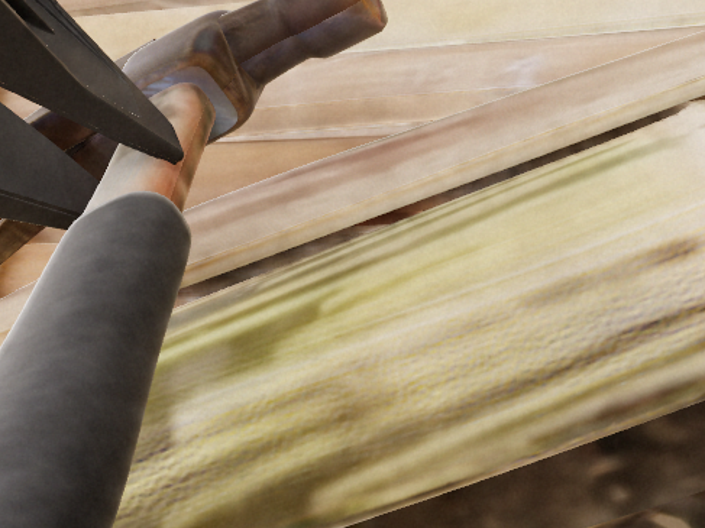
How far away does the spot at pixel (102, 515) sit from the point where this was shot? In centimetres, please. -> 19.2 cm
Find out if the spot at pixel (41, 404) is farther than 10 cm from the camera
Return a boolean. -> true
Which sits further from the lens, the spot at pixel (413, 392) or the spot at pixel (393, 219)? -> the spot at pixel (393, 219)
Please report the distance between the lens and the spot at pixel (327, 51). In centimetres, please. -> 35.0 cm
